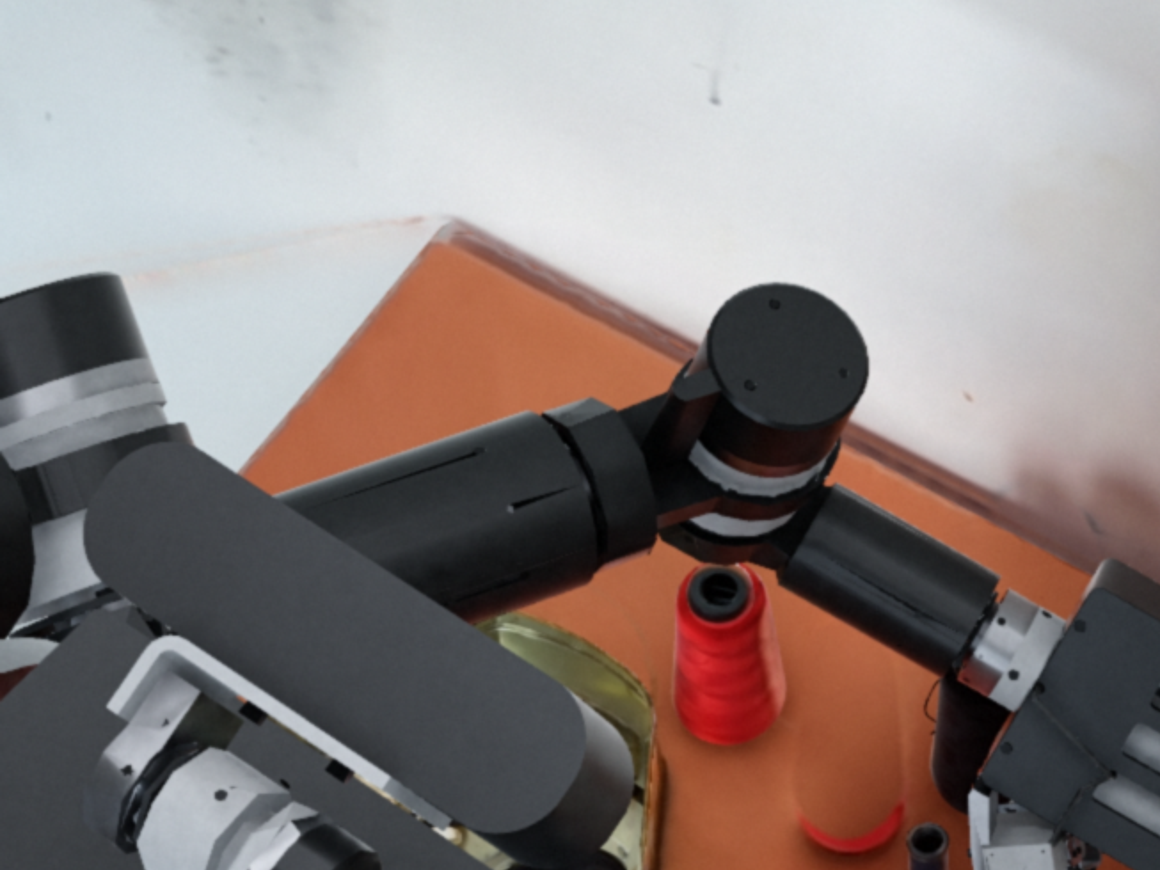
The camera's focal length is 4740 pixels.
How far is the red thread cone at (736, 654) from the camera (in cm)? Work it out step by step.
Physical span ≈ 5.0 cm
Endpoints: (673, 654), (779, 654)
Span in pixels = 779 − 673 = 106 px
Depth = focal length × physical span / span in pixels = 4740 × 5.0 / 106 = 223.6 cm
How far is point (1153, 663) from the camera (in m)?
2.00
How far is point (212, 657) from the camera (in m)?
1.22
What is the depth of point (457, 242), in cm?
243.3
